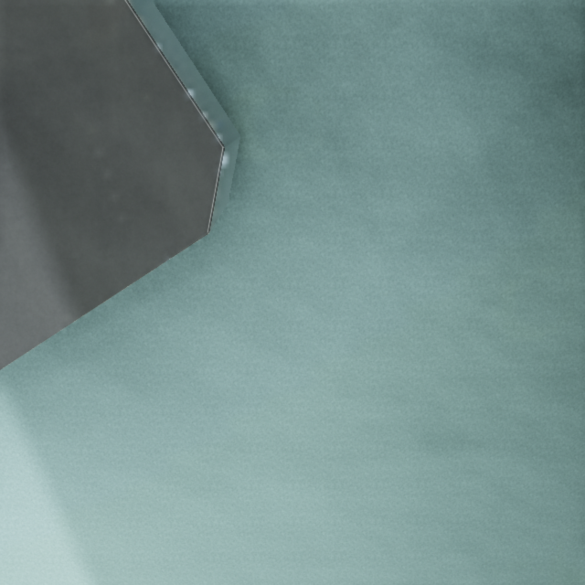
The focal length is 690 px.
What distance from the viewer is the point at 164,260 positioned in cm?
70.0

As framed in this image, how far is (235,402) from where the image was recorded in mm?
1020

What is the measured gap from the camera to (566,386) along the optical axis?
1012 mm

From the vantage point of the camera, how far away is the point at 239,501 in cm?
106.5

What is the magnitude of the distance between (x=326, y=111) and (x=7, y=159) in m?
0.41

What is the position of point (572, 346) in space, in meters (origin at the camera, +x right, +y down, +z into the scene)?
(0.405, 0.079, 0.995)

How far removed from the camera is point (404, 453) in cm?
104.2

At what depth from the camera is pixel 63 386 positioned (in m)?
1.01

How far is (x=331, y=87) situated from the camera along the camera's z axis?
2.945 feet

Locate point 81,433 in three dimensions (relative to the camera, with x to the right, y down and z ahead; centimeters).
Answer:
(-31.6, 21.2, 103.4)

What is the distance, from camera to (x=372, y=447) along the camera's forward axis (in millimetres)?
1040

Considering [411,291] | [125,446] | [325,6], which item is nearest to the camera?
[325,6]

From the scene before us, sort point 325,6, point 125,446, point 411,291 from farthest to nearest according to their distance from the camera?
point 125,446 > point 411,291 > point 325,6

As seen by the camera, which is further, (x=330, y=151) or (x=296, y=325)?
(x=296, y=325)

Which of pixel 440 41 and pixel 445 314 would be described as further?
pixel 445 314

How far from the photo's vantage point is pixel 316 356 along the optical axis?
1.00 meters

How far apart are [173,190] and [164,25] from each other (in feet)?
0.78

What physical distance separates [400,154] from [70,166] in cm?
44.3

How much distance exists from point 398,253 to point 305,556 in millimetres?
507

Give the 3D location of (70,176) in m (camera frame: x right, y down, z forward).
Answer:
(-0.218, -0.114, 0.677)

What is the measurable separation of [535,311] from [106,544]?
0.75 m

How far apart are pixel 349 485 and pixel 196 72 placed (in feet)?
2.10

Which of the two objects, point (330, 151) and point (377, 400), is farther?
point (377, 400)
